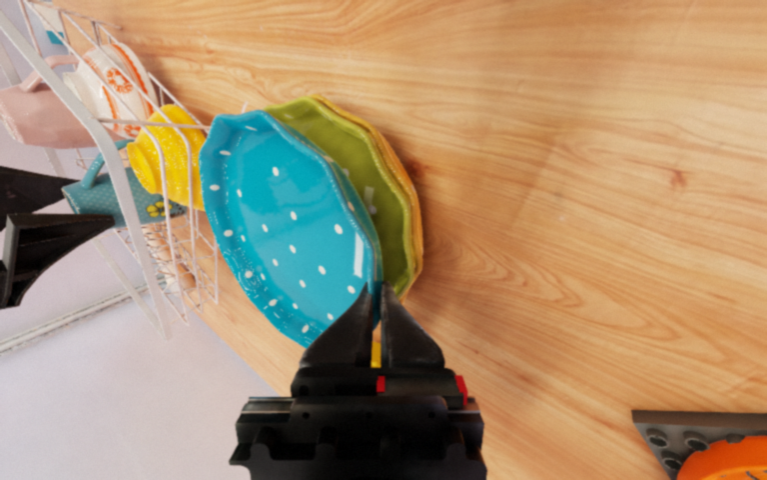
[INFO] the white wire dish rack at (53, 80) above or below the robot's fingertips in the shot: Above
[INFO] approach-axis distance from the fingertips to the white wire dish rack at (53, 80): 3.4 inches
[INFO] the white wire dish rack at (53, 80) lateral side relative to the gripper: Left
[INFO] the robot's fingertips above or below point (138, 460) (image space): Above
